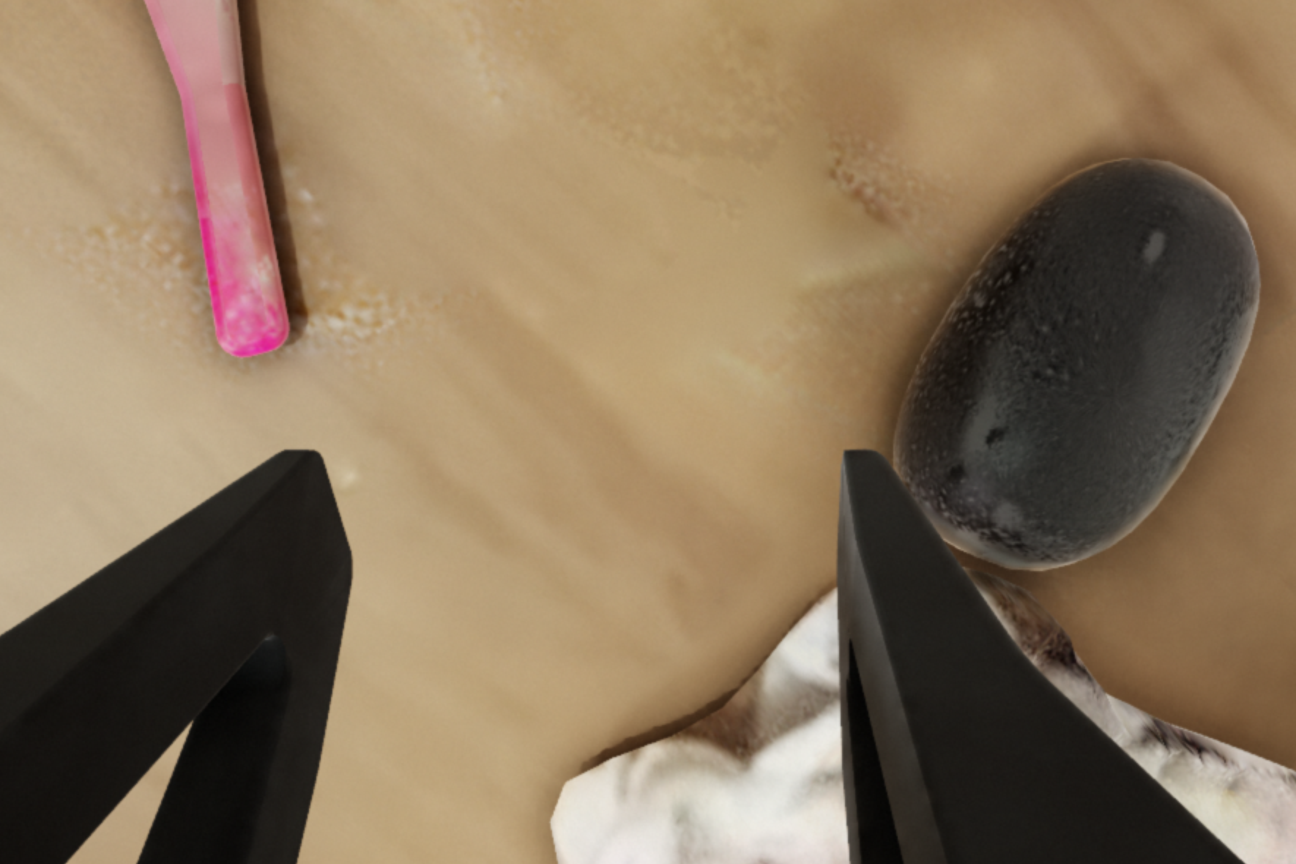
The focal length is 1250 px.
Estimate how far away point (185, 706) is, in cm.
7.8
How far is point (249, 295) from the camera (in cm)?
24.8
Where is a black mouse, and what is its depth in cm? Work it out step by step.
Pixel: (1110, 394)
Endpoints: (968, 552), (1195, 174)
Size in pixels = sqrt((1195 - 968)^2 + (552 - 174)^2) = 441 px
Real size: about 9.4 cm
Depth = focal length * real size / size in pixels = 1250 * 9.4 / 441 = 26.6 cm
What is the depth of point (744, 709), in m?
0.27
